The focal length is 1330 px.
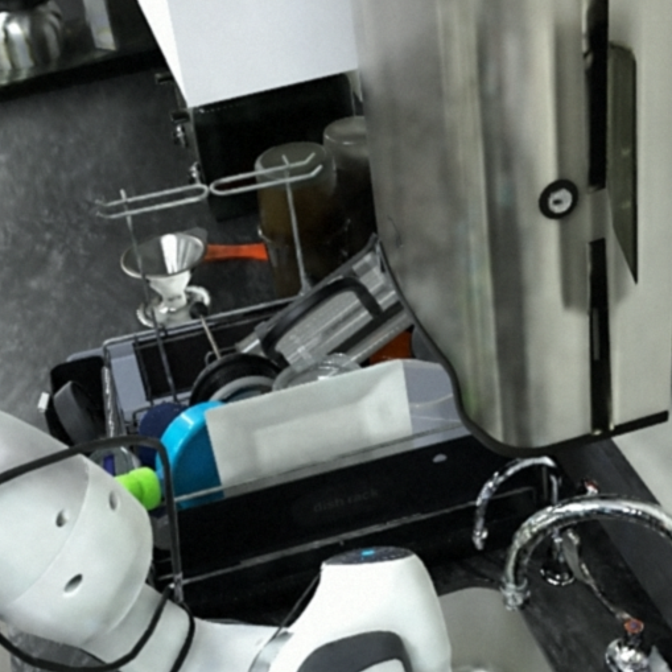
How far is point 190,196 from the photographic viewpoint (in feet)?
6.646

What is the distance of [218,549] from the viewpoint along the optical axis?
1.244 metres

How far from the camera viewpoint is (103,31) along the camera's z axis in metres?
2.418

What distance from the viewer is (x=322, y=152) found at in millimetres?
1638

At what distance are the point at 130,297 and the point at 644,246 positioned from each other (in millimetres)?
1050

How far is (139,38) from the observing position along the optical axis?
8.008ft

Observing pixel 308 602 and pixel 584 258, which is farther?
pixel 308 602

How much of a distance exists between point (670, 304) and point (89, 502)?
41.2 centimetres

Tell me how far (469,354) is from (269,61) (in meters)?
0.394

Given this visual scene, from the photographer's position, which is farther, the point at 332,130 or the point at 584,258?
the point at 332,130

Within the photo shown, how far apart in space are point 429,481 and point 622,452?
0.189 meters

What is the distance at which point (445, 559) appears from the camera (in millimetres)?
1322

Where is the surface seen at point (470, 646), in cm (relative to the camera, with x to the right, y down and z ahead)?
(13.8, 31.8, 136.9)

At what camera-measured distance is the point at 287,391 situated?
46.75 inches

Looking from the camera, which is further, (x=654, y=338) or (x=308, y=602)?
(x=308, y=602)

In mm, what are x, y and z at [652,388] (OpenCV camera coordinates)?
(227, 38, 949)

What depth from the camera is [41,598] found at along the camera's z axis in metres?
0.781
